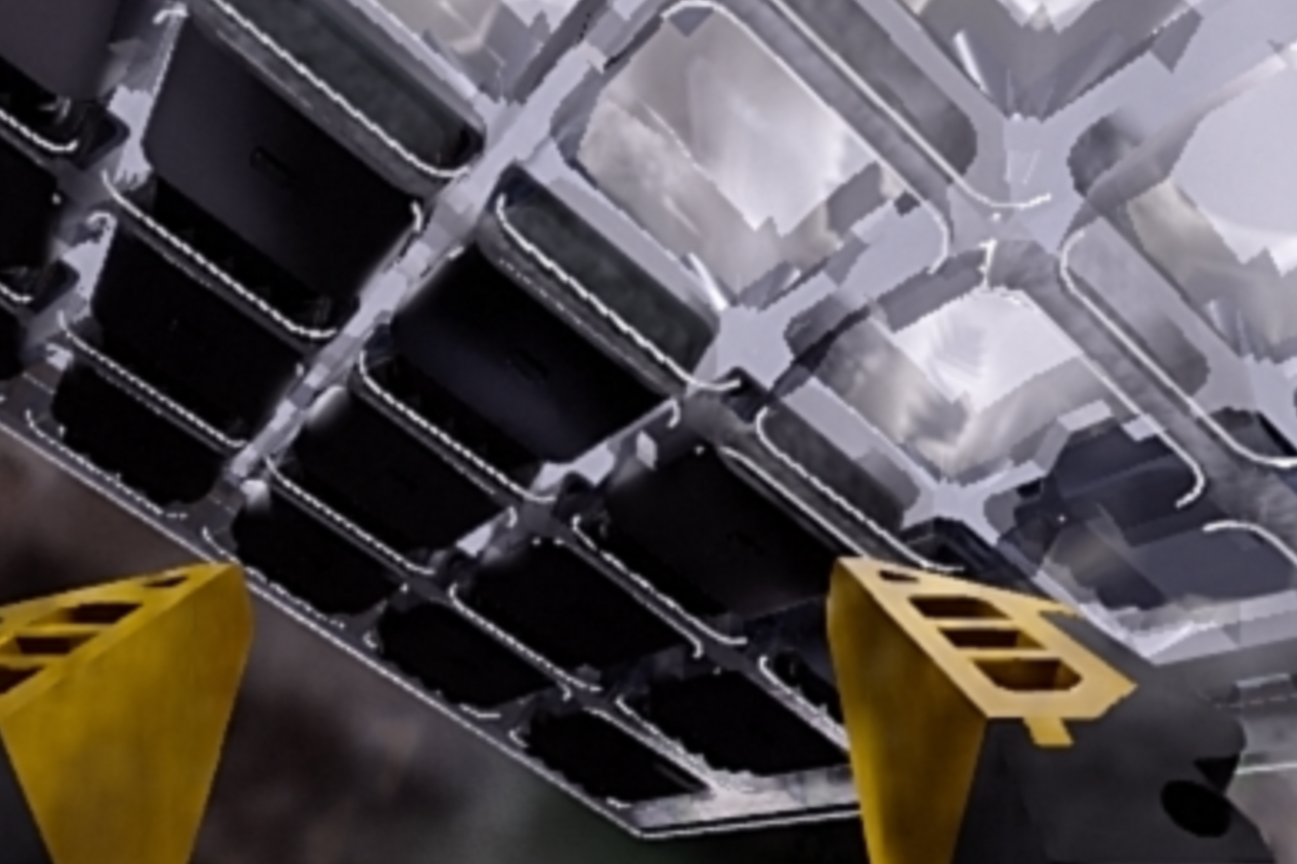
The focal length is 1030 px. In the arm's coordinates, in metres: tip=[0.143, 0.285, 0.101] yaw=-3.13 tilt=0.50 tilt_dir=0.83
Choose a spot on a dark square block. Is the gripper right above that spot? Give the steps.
Dark square block: pixel (45, 21)
Where the gripper would land: (634, 404)
Gap right in the picture ≈ -0.106 m
Gap up in the picture ≈ 0.056 m
Picture right, in the arm's axes = (cos(yaw), sin(yaw)) = (cos(-3.13), sin(-3.13)) = (-1.000, -0.012)
Picture up, in the arm's axes = (-sin(yaw), cos(yaw)) = (0.012, -1.000)
Move = gap right × picture right + gap up × picture up = -0.106 × (-1.000, -0.012) + 0.056 × (0.012, -1.000) = (0.107, -0.055) m
New position = tip + move = (0.143, 0.285) + (0.107, -0.055) = (0.250, 0.230) m
Distance to move = √(0.107² + (-0.055)²) = 0.120 m
Lined up (within 0.02 m)? 0.120 ≥ 0.02, so no
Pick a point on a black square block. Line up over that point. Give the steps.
Black square block: pixel (295, 175)
Where the gripper would land: (634, 404)
Gap right in the picture ≈ -0.063 m
Gap up in the picture ≈ 0.037 m
Picture right, in the arm's axes = (cos(yaw), sin(yaw)) = (cos(-3.13), sin(-3.13)) = (-1.000, -0.012)
Picture up, in the arm's axes = (-sin(yaw), cos(yaw)) = (0.012, -1.000)
Move = gap right × picture right + gap up × picture up = -0.063 × (-1.000, -0.012) + 0.037 × (0.012, -1.000) = (0.063, -0.036) m
New position = tip + move = (0.143, 0.285) + (0.063, -0.036) = (0.206, 0.249) m
Distance to move = √(0.063² + (-0.036)²) = 0.073 m
Lined up before moving (within 0.02 m)? 0.073 ≥ 0.02, so no
